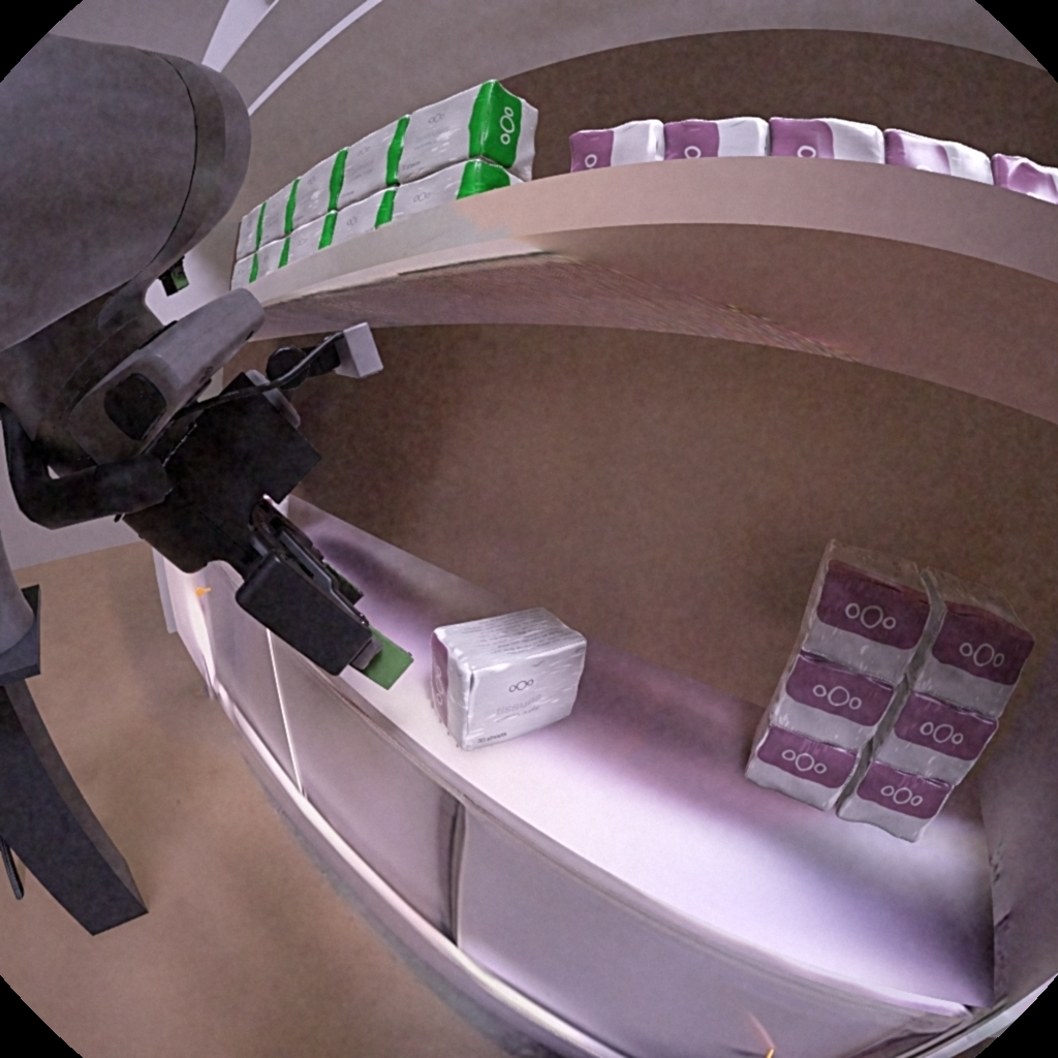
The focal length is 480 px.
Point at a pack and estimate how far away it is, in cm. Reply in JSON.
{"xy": [498, 655], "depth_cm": 30.5}
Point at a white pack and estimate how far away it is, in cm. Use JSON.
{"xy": [507, 136], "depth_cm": 26.7}
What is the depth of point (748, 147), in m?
0.165
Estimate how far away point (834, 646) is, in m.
0.247
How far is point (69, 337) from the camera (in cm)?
11.4
